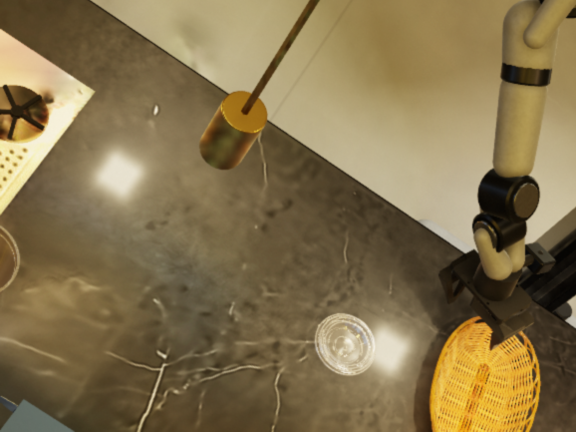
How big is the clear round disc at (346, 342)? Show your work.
Physical size ≈ 8.4 cm
Opposite edges: (320, 330), (373, 356)
Apparent size = sqrt((373 - 320)^2 + (356 - 330)^2) = 59 px
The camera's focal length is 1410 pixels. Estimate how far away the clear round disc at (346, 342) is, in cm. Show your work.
Distance from the camera = focal length * physical size / apparent size = 1410 * 8.4 / 59 = 200.7 cm
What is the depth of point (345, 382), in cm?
197.3
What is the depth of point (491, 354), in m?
2.069
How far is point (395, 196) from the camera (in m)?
3.186
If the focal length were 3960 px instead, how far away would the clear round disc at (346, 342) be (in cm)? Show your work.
Distance from the camera = focal length * physical size / apparent size = 3960 * 8.4 / 59 = 563.8 cm
